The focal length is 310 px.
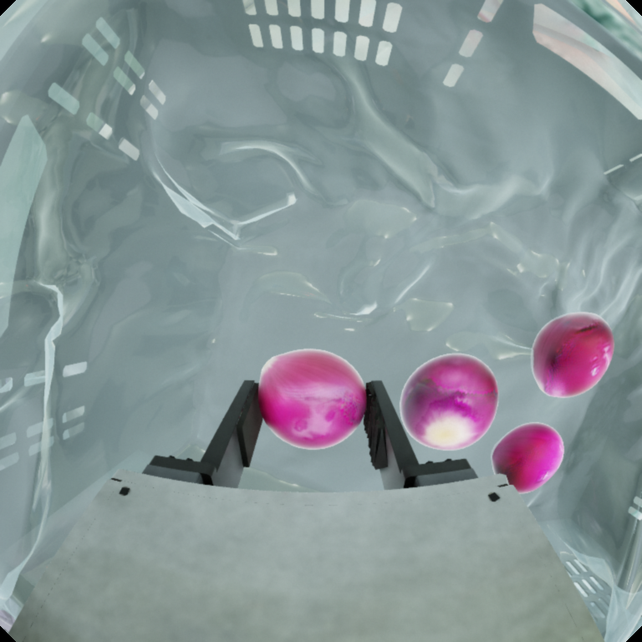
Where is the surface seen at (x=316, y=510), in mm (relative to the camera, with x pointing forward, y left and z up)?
(79, 1, -56)

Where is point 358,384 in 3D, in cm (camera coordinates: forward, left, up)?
(16.5, -2.1, -3.5)

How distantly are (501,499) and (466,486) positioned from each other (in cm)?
1.3

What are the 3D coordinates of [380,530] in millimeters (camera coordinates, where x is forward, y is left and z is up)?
(71, -17, -59)

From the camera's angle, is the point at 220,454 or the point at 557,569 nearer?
the point at 557,569

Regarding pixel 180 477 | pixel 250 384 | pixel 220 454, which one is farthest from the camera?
pixel 250 384

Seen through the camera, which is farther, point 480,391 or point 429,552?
point 480,391

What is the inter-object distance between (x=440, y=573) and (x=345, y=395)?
0.105 metres

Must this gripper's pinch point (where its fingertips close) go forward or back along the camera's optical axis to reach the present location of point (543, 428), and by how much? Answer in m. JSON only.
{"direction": "forward", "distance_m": 0.025}

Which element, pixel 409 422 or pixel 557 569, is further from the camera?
pixel 409 422

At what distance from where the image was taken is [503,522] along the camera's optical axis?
2.59 inches

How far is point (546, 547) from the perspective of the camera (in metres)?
0.052

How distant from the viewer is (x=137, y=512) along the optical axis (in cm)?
6.9

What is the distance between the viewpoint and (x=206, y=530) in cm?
6.8

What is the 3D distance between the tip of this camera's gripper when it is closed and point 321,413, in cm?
3.2

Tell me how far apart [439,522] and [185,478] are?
3.34 inches

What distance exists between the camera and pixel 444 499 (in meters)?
0.079

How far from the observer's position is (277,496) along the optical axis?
0.084m

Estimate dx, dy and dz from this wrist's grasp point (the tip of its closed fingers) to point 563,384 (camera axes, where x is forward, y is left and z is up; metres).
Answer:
(0.004, -0.197, -0.001)

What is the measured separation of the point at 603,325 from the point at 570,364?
0.047m

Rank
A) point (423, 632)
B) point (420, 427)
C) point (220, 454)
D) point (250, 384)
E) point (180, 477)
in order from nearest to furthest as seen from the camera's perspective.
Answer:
point (423, 632), point (180, 477), point (220, 454), point (250, 384), point (420, 427)

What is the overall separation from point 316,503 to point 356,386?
3.40 inches

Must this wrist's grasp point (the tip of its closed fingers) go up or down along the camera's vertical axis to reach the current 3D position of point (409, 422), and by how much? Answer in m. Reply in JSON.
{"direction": "down", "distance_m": 0.022}

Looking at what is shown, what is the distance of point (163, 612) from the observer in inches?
1.59

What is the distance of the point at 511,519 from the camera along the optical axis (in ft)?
0.216

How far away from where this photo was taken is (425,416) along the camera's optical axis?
190 mm
